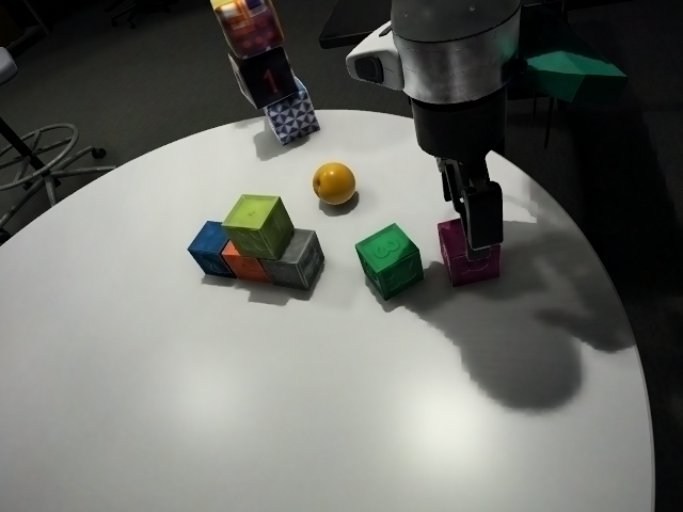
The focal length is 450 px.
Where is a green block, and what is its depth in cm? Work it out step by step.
Position in the image: (376, 253)
Edge pixels: (375, 233), (407, 288)
Span in pixels = √((407 − 375)² + (288 − 233)²) = 64 px
Physical span ≈ 7.3 cm
Distance from the camera = focal length × physical span / span in pixels = 450 × 7.3 / 64 = 51.3 cm
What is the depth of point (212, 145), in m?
0.854
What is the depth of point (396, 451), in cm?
40.5
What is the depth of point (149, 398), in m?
0.512
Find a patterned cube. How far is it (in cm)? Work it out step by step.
Position in the image: (290, 128)
Edge pixels: (269, 121), (311, 102)
Span in pixels = √((311 − 269)² + (121 − 102)²) = 46 px
Physical span ≈ 7.9 cm
Distance from the camera = focal length × physical span / span in pixels = 450 × 7.9 / 46 = 77.3 cm
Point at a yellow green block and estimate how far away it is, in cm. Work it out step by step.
Position in the image: (266, 235)
Edge pixels: (223, 221), (293, 230)
Span in pixels = √((293 − 223)² + (230 − 221)²) = 71 px
Physical span ≈ 8.6 cm
Distance from the camera = focal length × physical span / span in pixels = 450 × 8.6 / 71 = 54.5 cm
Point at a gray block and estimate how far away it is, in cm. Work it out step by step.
Position in the image: (304, 253)
Edge pixels: (273, 284), (320, 243)
Span in pixels = √((320 − 273)² + (284 − 243)²) = 62 px
Physical span ≈ 8.1 cm
Distance from the camera = focal length × physical span / span in pixels = 450 × 8.1 / 62 = 58.8 cm
